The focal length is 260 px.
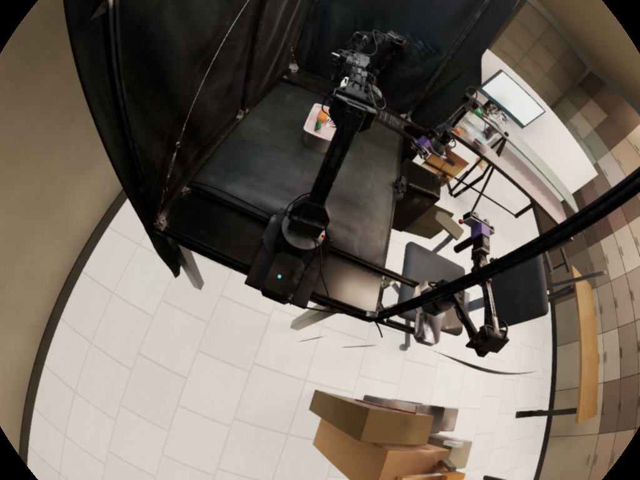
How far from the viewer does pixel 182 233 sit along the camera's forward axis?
26.81 inches

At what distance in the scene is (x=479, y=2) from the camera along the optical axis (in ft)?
2.203

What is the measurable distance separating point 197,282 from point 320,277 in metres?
0.768

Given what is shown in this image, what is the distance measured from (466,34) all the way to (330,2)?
2.338 ft

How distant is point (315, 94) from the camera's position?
122.1cm

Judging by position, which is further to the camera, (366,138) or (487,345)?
(366,138)

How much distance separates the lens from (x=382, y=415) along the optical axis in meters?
0.732

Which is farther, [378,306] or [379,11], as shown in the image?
[379,11]

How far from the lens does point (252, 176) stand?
865 mm

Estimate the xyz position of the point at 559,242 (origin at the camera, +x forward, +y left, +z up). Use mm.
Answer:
(258, -353, -4)

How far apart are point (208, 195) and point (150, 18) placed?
56.2 cm

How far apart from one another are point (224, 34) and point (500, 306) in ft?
5.452

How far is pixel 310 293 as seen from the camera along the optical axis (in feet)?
2.330

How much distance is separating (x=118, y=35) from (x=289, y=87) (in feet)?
3.660

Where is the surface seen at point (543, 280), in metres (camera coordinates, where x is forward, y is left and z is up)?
(0.897, -1.089, -0.196)

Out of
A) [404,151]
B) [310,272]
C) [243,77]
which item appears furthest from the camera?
[404,151]

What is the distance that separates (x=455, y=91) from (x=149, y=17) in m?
1.544

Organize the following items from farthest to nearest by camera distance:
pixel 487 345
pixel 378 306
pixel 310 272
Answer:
pixel 378 306
pixel 310 272
pixel 487 345

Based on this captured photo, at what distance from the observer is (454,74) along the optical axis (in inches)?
42.30

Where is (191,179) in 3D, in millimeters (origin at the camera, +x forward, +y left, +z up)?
(769, 433, 205)

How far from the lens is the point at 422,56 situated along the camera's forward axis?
1.051 metres

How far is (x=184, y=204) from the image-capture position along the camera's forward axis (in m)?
0.741

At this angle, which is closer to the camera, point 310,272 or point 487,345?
point 487,345
